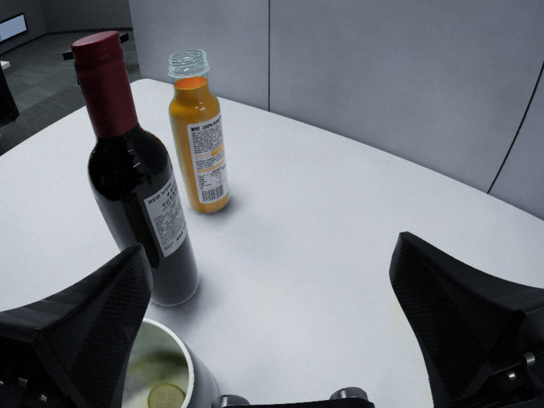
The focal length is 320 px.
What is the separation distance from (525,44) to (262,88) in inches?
17.09

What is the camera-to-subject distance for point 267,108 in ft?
1.871

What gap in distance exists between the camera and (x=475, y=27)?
0.289m

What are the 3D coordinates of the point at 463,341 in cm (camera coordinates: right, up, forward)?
(5.3, -3.9, 7.2)

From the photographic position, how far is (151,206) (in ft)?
0.652

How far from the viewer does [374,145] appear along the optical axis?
48.6 cm

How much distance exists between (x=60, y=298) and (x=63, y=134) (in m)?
0.600

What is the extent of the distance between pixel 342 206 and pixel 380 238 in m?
0.064

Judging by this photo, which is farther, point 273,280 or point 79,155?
point 79,155

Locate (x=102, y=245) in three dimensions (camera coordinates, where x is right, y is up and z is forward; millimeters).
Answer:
(-199, -51, 335)

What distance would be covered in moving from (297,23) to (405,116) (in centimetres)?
21.5

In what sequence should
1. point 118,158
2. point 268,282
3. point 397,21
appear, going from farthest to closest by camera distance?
point 397,21, point 268,282, point 118,158

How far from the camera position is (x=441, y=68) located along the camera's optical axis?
0.349 metres

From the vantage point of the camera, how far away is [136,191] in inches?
7.28

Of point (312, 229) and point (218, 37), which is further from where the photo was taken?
point (218, 37)

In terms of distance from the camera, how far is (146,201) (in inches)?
7.62

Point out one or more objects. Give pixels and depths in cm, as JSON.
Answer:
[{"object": "orange juice bottle", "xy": [209, 193], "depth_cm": 35.3}, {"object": "dark red wine bottle", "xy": [149, 204], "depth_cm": 19.6}]

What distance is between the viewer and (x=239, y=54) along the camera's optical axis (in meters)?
0.527
